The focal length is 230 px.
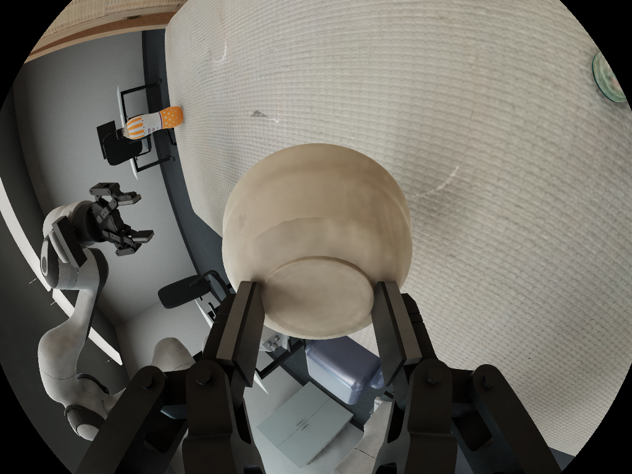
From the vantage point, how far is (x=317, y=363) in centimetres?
58.6

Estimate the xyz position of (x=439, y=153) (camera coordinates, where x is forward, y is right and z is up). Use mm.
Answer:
(183, 112, 76)

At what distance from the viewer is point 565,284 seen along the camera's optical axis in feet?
0.42

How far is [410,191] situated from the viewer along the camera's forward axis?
22.1 cm

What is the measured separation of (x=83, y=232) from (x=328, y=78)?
1.477 feet

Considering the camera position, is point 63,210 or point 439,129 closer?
point 439,129

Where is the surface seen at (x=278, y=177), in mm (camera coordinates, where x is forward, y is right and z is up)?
(94, -16, 25)

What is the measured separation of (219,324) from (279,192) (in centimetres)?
5.4

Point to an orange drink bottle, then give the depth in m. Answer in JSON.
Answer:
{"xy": [147, 124], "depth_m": 0.475}

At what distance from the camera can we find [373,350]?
0.39m

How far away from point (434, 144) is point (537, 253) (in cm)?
14.2

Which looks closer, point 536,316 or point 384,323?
point 384,323

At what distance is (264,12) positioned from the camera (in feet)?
0.72

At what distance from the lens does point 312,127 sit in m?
0.27

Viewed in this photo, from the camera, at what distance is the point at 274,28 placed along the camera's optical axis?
224mm

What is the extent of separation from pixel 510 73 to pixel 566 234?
14.1 centimetres

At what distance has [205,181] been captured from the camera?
0.61 meters
